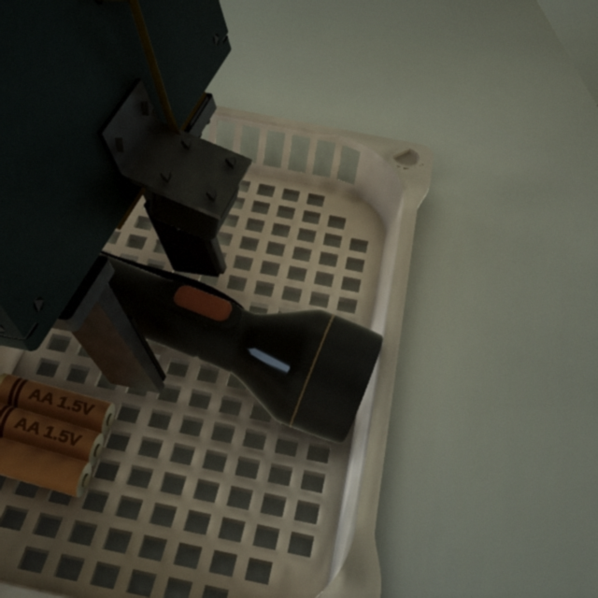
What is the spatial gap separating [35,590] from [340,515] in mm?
121

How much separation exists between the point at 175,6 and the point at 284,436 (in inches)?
7.12

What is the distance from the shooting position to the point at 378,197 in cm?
46.5

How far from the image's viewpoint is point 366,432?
34.4 cm

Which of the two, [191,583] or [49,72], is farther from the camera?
[191,583]

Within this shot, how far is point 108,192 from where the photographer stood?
0.271 m

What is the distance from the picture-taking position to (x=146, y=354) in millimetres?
324

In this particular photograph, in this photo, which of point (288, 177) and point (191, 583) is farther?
point (288, 177)

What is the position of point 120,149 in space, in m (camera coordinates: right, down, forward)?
(-0.056, -0.047, 0.268)

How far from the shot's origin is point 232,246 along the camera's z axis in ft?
1.448

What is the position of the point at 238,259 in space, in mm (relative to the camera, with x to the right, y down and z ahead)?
(-31, -20, 440)

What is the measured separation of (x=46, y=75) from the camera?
237 millimetres

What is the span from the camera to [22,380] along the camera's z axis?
0.360 meters

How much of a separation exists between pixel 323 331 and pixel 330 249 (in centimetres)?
11.2

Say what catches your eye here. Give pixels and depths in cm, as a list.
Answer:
- orange battery (12, 453): 33.6 cm
- white tray (385, 190): 45.8 cm
- black flashlight (290, 348): 33.9 cm

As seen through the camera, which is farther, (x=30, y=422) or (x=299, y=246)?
(x=299, y=246)

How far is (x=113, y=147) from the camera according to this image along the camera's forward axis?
267mm

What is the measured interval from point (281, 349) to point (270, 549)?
7.8cm
